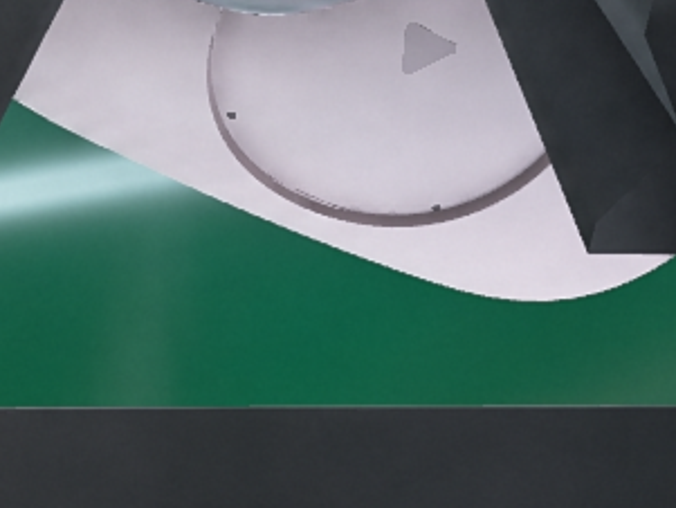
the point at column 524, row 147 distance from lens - 146 millimetres
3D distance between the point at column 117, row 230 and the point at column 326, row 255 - 47 millimetres
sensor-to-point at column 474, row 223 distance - 155 millimetres
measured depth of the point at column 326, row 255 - 205 millimetres
